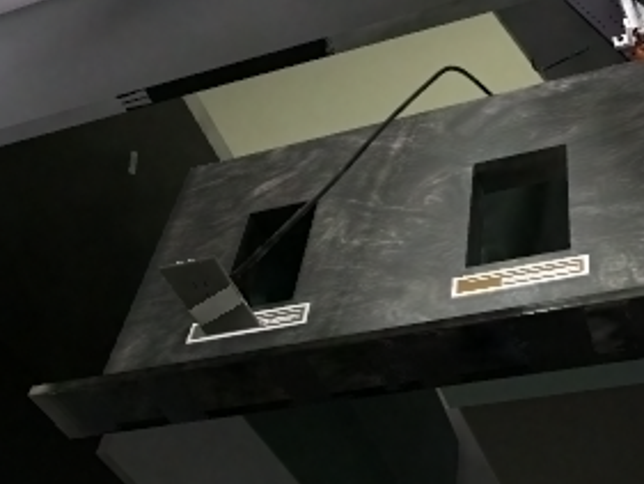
Input: depth of the spot at pixel (635, 446)
(Unit: feet)
Output: approx. 4.0 ft
Input: what's the real distance the spot at pixel (425, 152) to the spot at pixel (635, 446)
(Unit: feet)
Output: approx. 1.8 ft
Input: How far does the camera sit from the spot at pixel (356, 196)? (Unit: feet)
Output: approx. 4.8 ft
Input: Which is farther out, the spot at pixel (154, 363) or the spot at pixel (202, 228)?
Output: the spot at pixel (202, 228)
Input: How much distance separates the camera from the spot at pixel (461, 164)? (Unit: feet)
Output: approx. 4.7 ft
Input: Less than 10 ft from the camera: is that where the spot at pixel (425, 152) is?
Output: yes
Input: Distance from camera to the spot at pixel (303, 271): does it exceed 8 ft?
Output: no
